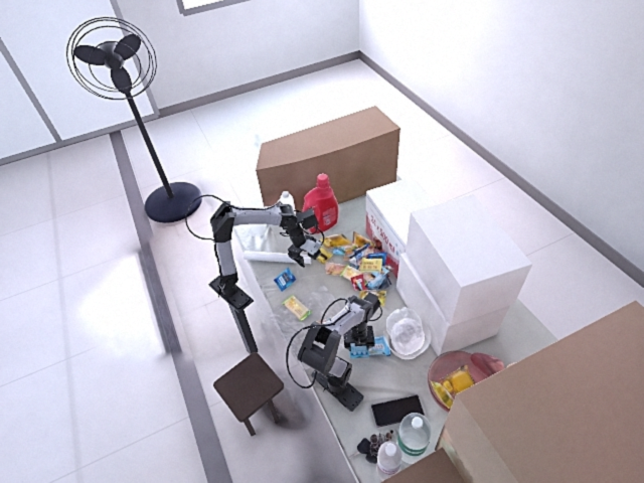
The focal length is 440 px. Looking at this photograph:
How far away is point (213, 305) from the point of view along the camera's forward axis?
2490mm

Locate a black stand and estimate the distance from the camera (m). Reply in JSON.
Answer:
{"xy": [163, 209], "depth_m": 2.981}

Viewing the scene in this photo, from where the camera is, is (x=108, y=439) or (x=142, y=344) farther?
(x=142, y=344)

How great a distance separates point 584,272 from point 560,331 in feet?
1.476

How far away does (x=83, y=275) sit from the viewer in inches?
106.39

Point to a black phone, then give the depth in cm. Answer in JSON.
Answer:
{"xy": [383, 418], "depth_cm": 148.9}

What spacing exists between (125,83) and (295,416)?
193.3cm

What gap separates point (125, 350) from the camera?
233.4cm

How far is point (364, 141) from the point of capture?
200.4 cm

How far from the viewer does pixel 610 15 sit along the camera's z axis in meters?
2.025

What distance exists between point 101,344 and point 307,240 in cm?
140.0

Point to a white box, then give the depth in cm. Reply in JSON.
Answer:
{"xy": [451, 239], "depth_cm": 143.3}

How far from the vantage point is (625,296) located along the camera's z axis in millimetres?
2357

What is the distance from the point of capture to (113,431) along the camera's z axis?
2.054 meters

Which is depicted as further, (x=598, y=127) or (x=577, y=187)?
(x=577, y=187)

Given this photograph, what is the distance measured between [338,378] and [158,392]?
3.788 ft

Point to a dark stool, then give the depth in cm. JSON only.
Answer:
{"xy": [245, 387], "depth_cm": 184.5}

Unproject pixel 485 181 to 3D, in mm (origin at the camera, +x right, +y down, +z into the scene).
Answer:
(1125, -412, 3031)

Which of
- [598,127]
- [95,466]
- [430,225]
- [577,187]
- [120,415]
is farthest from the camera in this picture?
[577,187]

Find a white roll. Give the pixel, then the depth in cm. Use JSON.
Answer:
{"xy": [279, 256], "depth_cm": 196.1}

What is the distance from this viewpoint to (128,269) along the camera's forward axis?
271.1 centimetres

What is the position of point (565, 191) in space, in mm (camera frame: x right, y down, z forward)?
(1456, -298, 2639)
